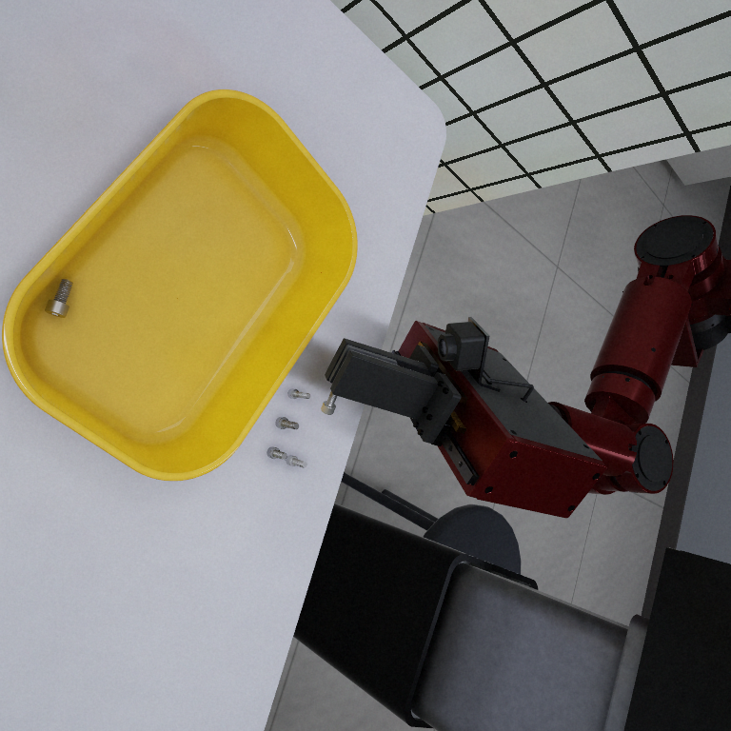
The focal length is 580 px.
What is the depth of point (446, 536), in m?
1.03
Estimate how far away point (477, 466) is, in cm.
33.1
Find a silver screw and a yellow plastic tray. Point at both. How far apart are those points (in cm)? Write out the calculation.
Silver screw: pixel (56, 308), depth: about 36.4 cm
Yellow plastic tray: pixel (169, 365), depth: about 42.3 cm
Difference in the image plane: about 6.3 cm
Depth difference = 42.3 - 36.4 = 5.9 cm
Straight-line distance = sqrt(difference in the image plane^2 + depth difference^2) = sqrt(6.3^2 + 5.9^2) = 8.6 cm
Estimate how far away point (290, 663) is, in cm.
138.6
